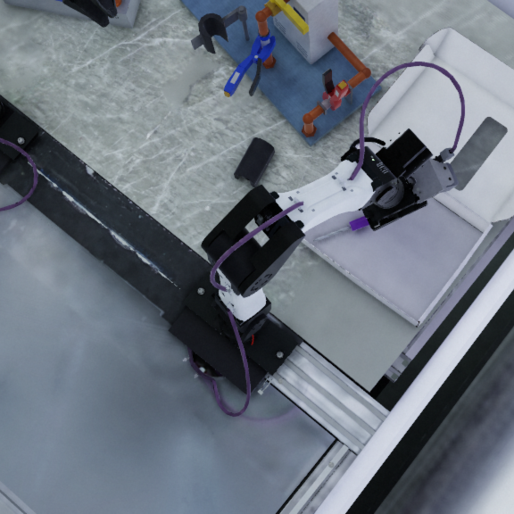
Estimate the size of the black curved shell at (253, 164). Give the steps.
Actual size ≈ 7.8 cm
Endpoints: (245, 179), (266, 141)
Size in the image = √((266 - 245)² + (179 - 141)²) = 43 px
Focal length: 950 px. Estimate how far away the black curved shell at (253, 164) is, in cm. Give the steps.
Distance from the camera = focal length · actual size / size in the image = 950 · 7.8 / 43 = 172.3 cm
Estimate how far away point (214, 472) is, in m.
1.596
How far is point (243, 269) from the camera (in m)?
1.249
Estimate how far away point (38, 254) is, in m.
1.691
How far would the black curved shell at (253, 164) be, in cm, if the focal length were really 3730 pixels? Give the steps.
Distance from the camera = focal length · actual size / size in the image = 3730 · 7.8 / 43 = 676.6 cm
